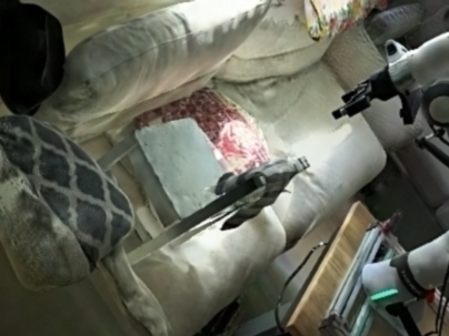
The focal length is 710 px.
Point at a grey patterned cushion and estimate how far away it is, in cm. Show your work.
Position in the image: (51, 173)
Endpoints: (17, 115), (89, 274)
Span in pixels = sqrt((89 - 17)^2 + (274 - 115)^2) = 175 px
Physical span ≈ 39.0 cm
Depth = focal length * physical span / span in pixels = 710 * 39.0 / 175 = 158.2 cm
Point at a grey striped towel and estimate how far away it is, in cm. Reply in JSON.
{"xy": [291, 168], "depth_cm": 171.0}
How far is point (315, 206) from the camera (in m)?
2.659
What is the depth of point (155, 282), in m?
1.950
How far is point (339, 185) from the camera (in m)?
2.769
